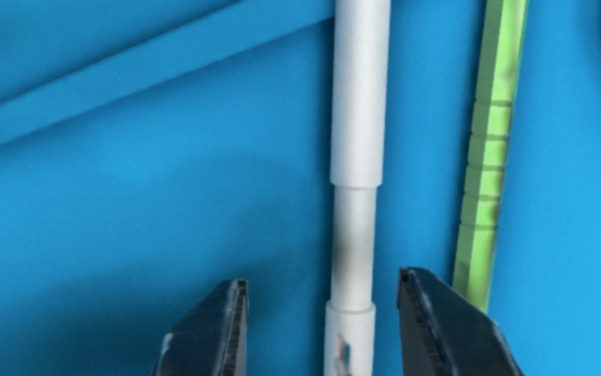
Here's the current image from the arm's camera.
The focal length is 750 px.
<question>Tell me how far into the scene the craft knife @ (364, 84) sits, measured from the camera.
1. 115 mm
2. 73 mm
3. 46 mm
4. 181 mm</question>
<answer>1.</answer>
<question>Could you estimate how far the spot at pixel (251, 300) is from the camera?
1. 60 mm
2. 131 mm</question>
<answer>2.</answer>
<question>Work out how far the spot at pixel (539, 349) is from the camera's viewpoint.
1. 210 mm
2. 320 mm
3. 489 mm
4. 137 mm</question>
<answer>4.</answer>
